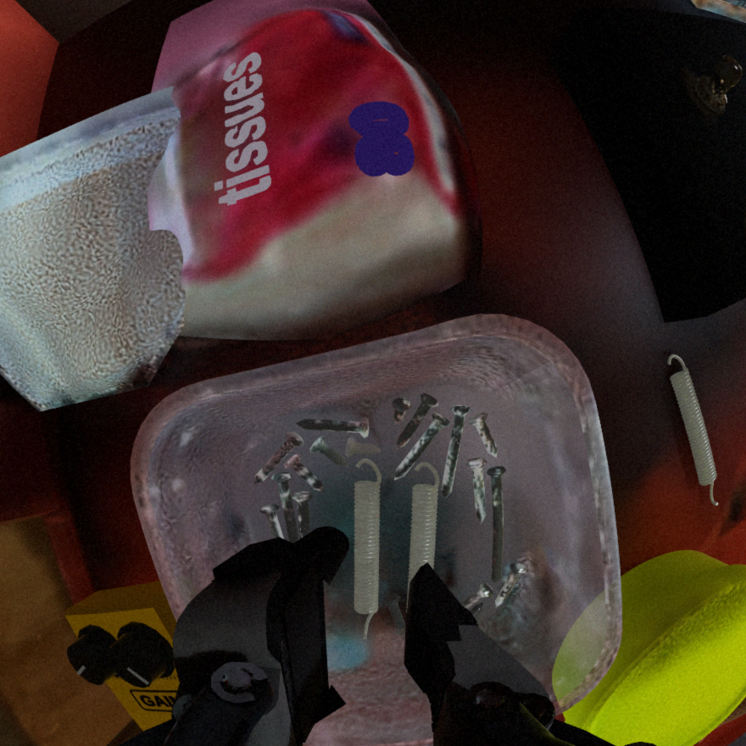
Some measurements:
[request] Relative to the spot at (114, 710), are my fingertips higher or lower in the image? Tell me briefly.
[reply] In the image, the fingertips appear higher than the spot at (114, 710).
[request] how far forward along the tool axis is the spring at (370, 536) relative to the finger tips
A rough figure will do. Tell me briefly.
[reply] It's 2 centimetres.
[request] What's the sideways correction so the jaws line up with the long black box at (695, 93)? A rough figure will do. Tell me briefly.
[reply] It comes to 12 centimetres right.
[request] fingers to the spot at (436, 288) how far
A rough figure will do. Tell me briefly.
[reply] That's about 9 centimetres.
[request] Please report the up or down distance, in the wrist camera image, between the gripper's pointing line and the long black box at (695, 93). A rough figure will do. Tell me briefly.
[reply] 16 centimetres up relative to the gripper axis.
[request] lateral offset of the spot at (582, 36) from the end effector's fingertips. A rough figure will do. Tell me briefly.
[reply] Best guess: 8 centimetres right.
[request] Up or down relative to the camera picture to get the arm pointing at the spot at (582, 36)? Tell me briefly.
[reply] Shift up, then it points at the spot at (582, 36).
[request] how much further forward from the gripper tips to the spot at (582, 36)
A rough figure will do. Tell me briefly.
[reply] 3 centimetres or so.
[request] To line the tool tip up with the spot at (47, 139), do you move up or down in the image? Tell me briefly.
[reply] Head up to aim at the spot at (47, 139).
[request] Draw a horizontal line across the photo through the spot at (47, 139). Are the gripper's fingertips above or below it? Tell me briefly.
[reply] The gripper's fingertips appear below the spot at (47, 139) in the photo.
